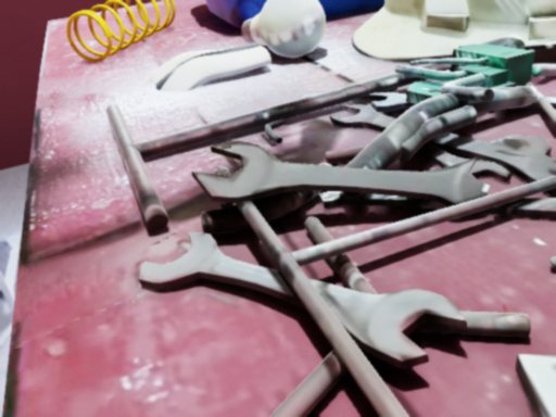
what is distance of point [293, 412] to the camera
Answer in cm. Just the number. -> 15.2
Work out how far the yellow coil spring at pixel [108, 34] is from point [403, 253]. Answer in cm. Just the number. -> 44.5
What's the distance to the yellow coil spring at pixel [108, 34] from the camera position? Answer in cm. Just the number. -> 55.4
Give the depth of the grey open-end wrench at pixel [393, 313] relative to the camera. Answer in cm. Just the number. -> 17.6
Point [119, 263]: less than 20 centimetres from camera? Return a boolean. -> False
Range to point [90, 361]? Answer in cm. Just the number. -> 19.0
Is point [130, 92] or point [403, 253] the nearer one? -> point [403, 253]
